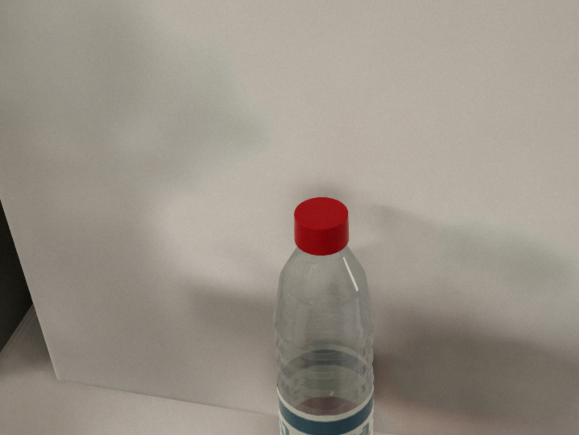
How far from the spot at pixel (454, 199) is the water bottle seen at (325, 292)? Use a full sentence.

The spot at pixel (454, 199) lies at a distance from the water bottle seen at (325, 292) of about 0.092 m.

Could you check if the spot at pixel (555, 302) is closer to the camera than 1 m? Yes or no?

Yes

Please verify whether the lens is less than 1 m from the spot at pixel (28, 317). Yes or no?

Yes

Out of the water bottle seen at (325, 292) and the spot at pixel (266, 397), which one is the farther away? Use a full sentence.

Comparing the water bottle seen at (325, 292) with the spot at pixel (266, 397), the object at greater depth is the spot at pixel (266, 397).

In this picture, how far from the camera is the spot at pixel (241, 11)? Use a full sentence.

The camera is separated from the spot at pixel (241, 11) by 0.490 m.

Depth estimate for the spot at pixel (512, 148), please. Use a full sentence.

The scene depth at the spot at pixel (512, 148) is 0.501 m.

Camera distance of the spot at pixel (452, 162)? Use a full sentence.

The spot at pixel (452, 162) appears at a camera distance of 0.515 m.

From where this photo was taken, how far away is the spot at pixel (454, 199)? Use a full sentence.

By my estimate, the spot at pixel (454, 199) is 0.530 m from the camera.

